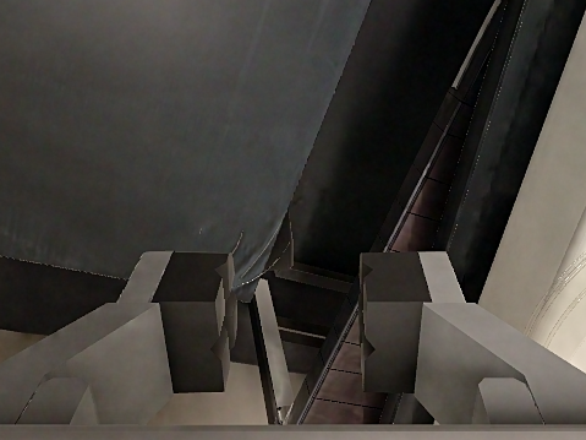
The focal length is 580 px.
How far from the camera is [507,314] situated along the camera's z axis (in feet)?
0.602

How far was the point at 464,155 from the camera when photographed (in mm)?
191

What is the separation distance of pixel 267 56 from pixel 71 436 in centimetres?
16.4

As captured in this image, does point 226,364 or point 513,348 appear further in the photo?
point 226,364

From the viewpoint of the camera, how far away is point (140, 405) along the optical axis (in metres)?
0.087

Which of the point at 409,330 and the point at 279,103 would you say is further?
the point at 279,103

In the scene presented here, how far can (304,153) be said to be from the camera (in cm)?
21.9

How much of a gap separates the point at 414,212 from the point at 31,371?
0.595 ft

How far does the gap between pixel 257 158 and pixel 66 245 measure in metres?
0.079

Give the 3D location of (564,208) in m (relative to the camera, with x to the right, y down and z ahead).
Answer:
(0.076, -0.003, 0.158)

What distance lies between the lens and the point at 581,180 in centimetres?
15.2

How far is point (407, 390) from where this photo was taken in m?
0.092

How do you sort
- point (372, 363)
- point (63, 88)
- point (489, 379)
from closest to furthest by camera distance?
point (489, 379) → point (372, 363) → point (63, 88)

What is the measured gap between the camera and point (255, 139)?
0.213 metres

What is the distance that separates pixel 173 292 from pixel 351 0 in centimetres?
14.1

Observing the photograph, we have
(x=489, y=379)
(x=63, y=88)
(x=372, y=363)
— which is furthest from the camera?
(x=63, y=88)

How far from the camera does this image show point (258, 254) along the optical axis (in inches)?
9.37

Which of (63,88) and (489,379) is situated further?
(63,88)

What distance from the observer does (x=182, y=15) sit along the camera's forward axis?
18.8 centimetres

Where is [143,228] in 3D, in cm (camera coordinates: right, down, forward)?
(-5.6, 0.3, 22.4)

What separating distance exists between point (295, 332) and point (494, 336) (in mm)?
317

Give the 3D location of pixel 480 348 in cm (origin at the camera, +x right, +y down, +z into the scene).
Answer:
(2.4, 1.7, 7.4)

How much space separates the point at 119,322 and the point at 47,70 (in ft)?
0.450
